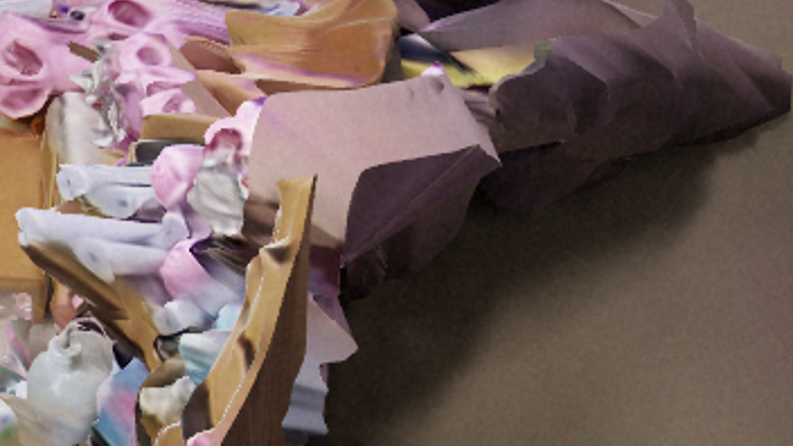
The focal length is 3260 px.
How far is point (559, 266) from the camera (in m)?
3.392
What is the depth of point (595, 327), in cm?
331.6
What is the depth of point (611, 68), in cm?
327.3
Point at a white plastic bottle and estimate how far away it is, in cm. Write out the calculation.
Pixel: (73, 406)
Edge pixels: (27, 397), (96, 397)
Size in pixels = 96 - 27 = 69 px
Physical size: about 6.4 cm
Distance from the camera = focal length * physical size / size in pixels = 3260 * 6.4 / 69 = 302.4 cm
